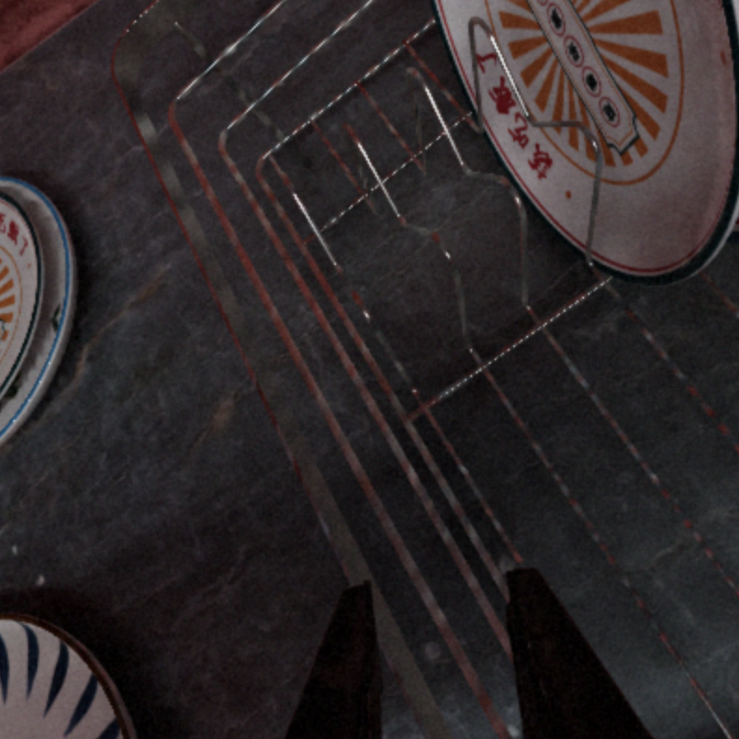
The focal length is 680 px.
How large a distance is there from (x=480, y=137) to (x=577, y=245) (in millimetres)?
94

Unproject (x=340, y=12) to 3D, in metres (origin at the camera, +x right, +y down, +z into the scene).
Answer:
(-0.017, -0.211, 0.403)

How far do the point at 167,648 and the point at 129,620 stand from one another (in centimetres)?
2.8

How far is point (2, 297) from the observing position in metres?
0.44

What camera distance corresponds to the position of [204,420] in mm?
367

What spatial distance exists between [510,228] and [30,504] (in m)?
0.32

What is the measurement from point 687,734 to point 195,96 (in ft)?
1.40

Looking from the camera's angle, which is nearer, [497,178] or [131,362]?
[497,178]

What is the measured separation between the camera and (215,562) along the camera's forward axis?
0.34m

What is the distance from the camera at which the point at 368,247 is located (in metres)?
0.35

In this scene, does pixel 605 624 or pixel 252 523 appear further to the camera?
pixel 252 523

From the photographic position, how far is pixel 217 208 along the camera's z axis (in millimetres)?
289

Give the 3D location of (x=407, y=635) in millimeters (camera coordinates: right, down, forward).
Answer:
(17, 116, 293)

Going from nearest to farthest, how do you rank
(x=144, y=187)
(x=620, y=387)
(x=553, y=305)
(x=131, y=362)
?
(x=620, y=387) < (x=553, y=305) < (x=131, y=362) < (x=144, y=187)

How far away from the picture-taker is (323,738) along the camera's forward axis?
69 mm

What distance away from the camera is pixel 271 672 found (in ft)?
1.03

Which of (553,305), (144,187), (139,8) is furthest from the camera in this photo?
(139,8)

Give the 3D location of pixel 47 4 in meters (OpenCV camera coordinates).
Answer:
(-0.247, -0.280, 0.530)

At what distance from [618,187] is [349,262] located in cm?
14.6

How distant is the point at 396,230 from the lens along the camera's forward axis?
348 millimetres

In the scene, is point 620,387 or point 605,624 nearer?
point 605,624

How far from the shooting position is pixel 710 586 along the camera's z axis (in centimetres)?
25.1

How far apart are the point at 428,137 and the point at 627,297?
0.450 ft
